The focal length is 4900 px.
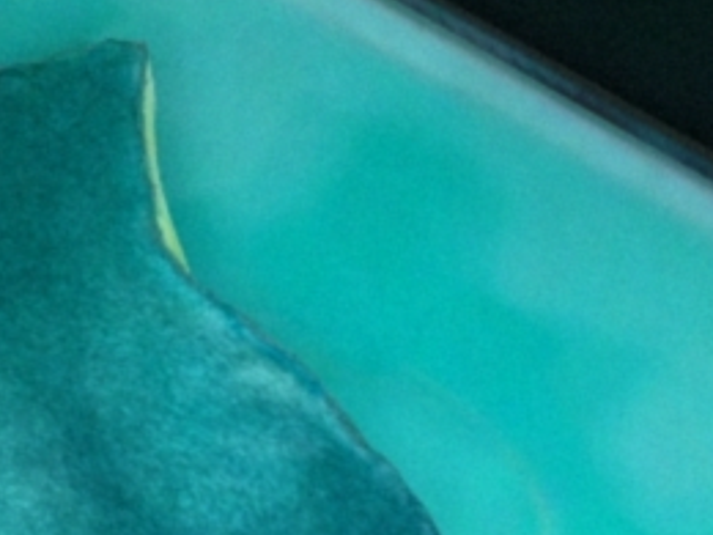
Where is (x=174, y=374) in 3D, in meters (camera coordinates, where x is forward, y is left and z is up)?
(0.598, 0.022, -0.013)

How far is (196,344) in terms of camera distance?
1.974 ft

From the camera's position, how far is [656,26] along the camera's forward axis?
628mm

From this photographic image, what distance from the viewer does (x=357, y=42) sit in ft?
2.134

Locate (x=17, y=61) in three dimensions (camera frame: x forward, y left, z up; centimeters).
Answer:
(65.0, 4.5, 2.7)

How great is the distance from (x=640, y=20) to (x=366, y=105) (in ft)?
0.131

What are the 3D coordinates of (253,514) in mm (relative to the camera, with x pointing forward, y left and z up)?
(586, 12, -30)

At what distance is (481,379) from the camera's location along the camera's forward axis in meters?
0.620

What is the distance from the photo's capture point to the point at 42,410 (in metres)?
0.594

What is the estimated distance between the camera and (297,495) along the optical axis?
588 millimetres

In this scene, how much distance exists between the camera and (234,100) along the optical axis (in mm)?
646

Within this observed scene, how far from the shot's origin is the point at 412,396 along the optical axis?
618mm

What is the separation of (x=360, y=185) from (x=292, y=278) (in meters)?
0.017

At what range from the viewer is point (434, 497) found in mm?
608
